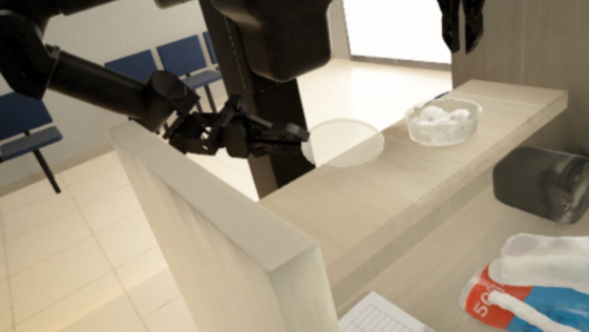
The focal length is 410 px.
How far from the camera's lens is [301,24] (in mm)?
894

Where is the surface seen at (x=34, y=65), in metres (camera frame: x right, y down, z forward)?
(-0.420, -0.162, 0.671)

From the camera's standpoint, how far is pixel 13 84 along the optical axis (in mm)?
675

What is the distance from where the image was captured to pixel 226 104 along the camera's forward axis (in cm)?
91.1

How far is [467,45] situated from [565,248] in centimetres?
44.5

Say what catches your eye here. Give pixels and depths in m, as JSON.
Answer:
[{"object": "white cotton wool roll", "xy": [523, 265], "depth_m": 0.764}, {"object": "clear round plastic bowl", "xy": [468, 126], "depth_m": 0.801}, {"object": "clear plastic lid", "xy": [359, 147], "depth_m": 0.770}, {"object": "white cotton strip", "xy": [556, 330], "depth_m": 0.667}]

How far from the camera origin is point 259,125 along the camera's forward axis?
810 millimetres

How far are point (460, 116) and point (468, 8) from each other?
0.687ft

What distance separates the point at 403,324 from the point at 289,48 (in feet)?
1.97

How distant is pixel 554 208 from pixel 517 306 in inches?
12.18

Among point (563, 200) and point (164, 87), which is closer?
point (164, 87)

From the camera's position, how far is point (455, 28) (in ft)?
2.75

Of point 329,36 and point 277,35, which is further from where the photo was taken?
point 329,36

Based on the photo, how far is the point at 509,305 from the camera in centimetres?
73.1

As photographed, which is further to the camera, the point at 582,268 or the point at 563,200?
the point at 563,200

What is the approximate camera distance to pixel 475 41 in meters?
0.81

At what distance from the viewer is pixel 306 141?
0.80m

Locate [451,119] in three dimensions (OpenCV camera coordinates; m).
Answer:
(0.322, -0.096, 0.831)
